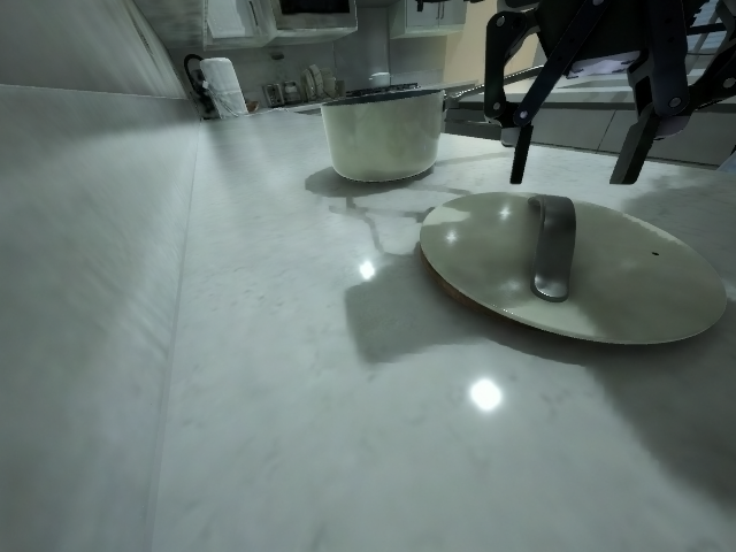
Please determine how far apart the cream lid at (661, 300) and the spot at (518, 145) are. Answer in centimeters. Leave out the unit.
13.3

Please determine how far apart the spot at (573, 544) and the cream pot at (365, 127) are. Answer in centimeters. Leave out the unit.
40.1

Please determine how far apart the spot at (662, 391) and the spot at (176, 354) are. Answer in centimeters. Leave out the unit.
28.7

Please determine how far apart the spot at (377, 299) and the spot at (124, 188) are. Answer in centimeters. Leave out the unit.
23.8

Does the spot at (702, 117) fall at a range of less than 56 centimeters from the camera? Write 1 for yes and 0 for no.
0

